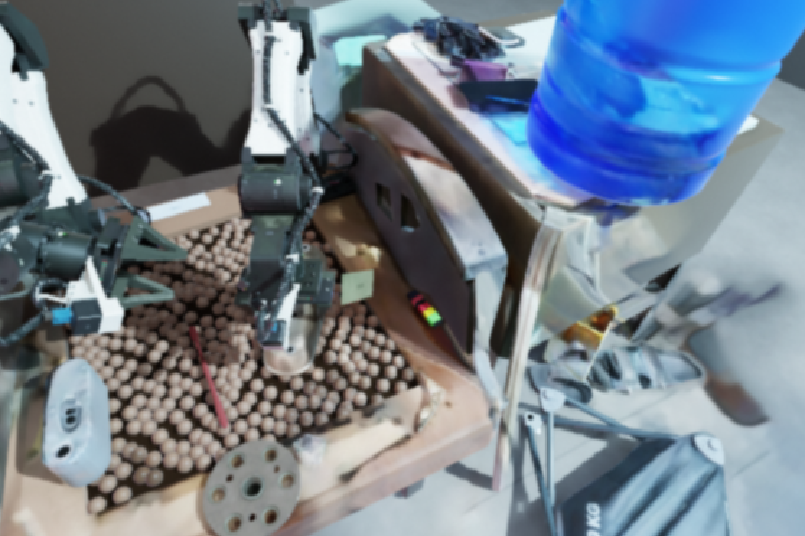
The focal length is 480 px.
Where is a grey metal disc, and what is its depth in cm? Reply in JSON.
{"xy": [243, 490], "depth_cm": 59.2}
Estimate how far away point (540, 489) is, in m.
0.968
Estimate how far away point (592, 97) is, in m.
0.578
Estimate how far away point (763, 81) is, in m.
0.535
